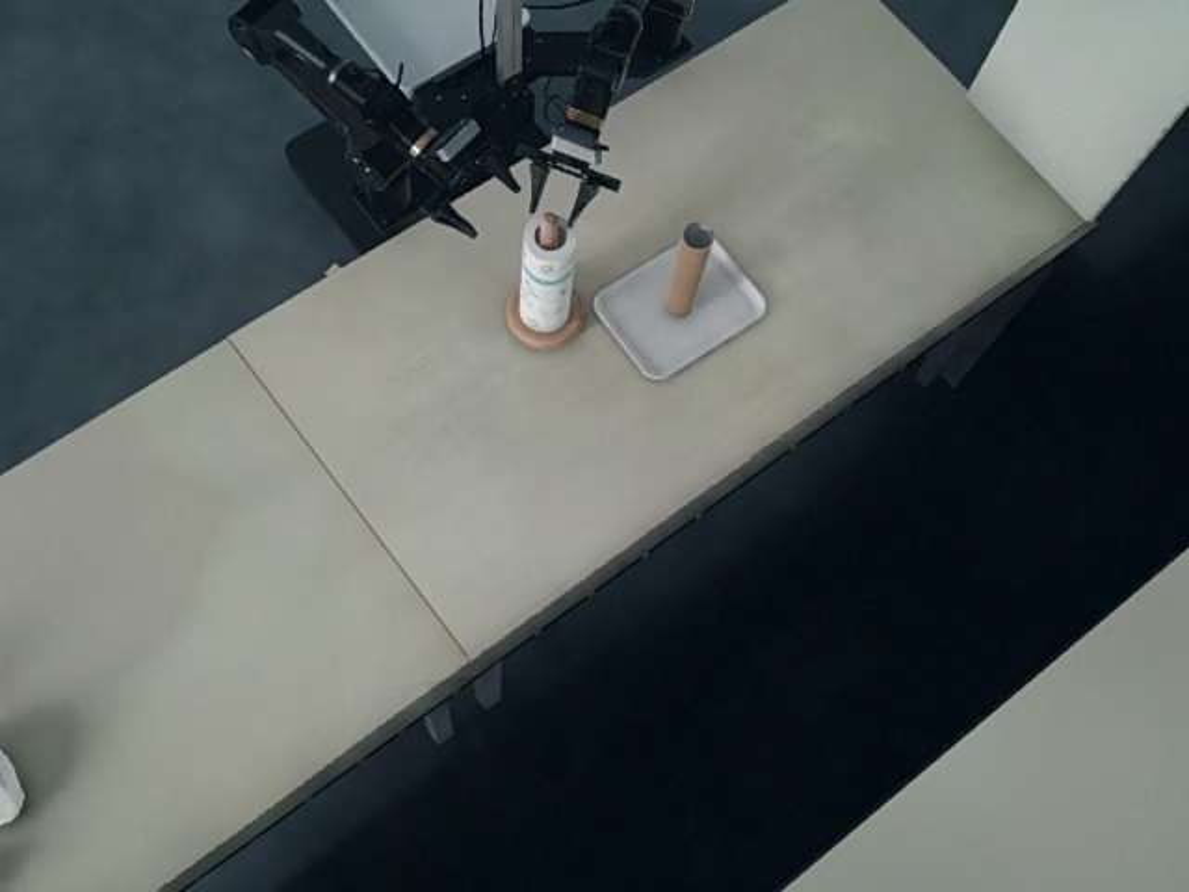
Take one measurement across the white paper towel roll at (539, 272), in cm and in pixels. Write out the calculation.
Actual span ≈ 7.9 cm
Edge pixels: (522, 271), (572, 276)
Span in the image = √((572 - 522)² + (276 - 271)²) = 50 px
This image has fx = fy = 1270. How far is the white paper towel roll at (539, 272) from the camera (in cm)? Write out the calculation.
Depth = focal length × actual span / span in the image = 1270 × 7.9 / 50 = 200.7 cm
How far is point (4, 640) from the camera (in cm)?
193.0
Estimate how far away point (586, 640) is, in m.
2.75
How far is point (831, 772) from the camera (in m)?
2.69
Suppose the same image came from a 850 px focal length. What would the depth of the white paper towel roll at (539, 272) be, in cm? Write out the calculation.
Depth = focal length × actual span / span in the image = 850 × 7.9 / 50 = 134.3 cm
